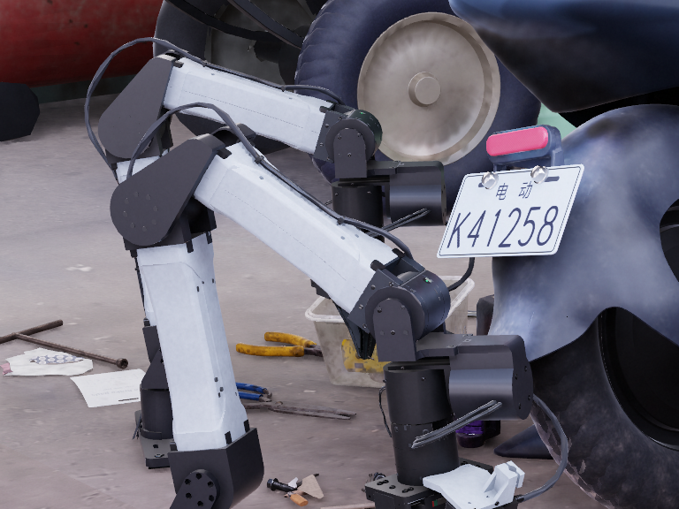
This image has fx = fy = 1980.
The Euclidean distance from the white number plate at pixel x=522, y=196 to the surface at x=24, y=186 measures 7.7ft.
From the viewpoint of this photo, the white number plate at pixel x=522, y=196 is 6.2ft away.
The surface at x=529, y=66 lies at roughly 6.6ft from the camera.
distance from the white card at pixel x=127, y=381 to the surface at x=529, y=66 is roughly 2.7ft
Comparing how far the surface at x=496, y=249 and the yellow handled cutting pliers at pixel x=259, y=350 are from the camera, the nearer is the surface at x=496, y=249.
